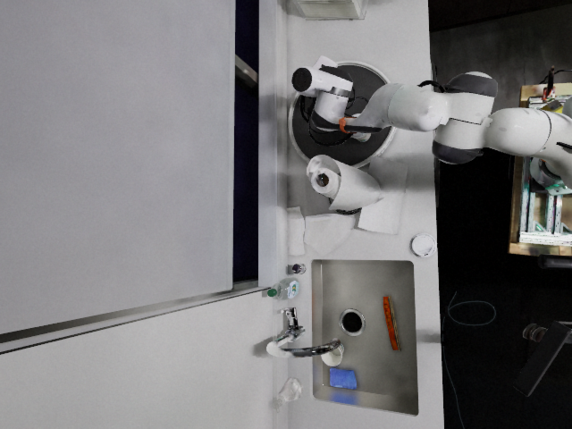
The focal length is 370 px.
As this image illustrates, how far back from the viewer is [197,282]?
1.135 meters

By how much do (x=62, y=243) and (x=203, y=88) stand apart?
0.677 m

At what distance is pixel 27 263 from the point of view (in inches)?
26.65

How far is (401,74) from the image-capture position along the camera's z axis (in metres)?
1.444

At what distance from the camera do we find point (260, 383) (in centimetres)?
135.4

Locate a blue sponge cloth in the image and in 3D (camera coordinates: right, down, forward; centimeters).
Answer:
(348, 379), at (26.3, 69.8, 157.9)

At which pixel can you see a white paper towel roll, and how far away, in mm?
[348,189], 1261 mm

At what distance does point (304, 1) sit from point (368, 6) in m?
0.263

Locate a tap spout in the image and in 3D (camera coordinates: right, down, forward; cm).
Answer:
(334, 341), at (15.8, 41.3, 120.9)

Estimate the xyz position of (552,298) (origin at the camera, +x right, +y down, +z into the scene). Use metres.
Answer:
(1.364, 0.432, 1.907)

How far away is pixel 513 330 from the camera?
196.4 cm

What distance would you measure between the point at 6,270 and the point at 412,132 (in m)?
1.295

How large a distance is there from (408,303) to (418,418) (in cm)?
41.5

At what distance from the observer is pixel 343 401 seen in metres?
1.472

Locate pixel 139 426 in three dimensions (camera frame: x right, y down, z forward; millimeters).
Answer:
(-323, 470, 825)

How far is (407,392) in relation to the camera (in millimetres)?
1503

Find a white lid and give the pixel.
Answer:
(422,247)

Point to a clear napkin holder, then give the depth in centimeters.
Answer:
(353, 9), 146.1 centimeters

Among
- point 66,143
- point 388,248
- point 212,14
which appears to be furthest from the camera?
point 388,248

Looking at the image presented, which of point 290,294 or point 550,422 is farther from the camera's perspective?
point 550,422

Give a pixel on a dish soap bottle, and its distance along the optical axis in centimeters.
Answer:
[288, 290], 143.0 centimeters

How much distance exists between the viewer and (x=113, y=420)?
0.760 meters

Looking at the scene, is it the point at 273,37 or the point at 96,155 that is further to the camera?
the point at 273,37
